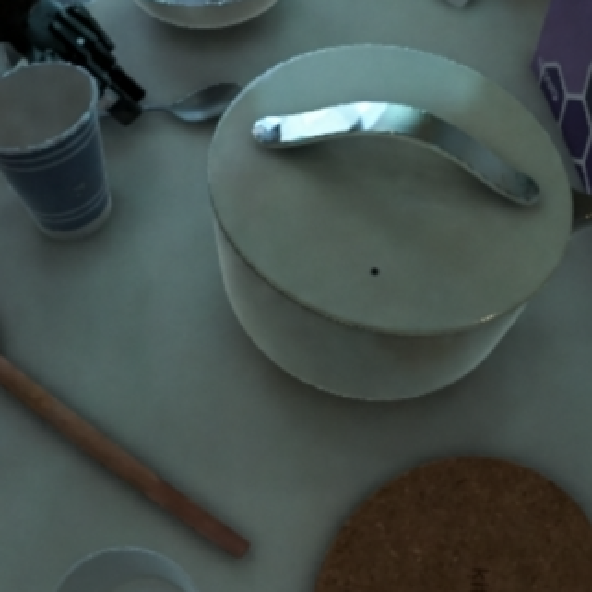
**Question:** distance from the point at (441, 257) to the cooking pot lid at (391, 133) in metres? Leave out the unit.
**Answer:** 0.06

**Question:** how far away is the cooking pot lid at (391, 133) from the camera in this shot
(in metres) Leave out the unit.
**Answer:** 0.31

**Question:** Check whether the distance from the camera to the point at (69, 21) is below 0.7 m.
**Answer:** Yes.

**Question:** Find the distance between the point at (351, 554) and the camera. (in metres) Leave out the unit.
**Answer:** 0.34

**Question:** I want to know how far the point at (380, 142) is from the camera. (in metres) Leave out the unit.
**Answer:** 0.34

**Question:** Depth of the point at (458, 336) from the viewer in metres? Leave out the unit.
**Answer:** 0.30

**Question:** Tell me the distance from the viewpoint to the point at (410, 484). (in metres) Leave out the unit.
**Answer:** 0.37

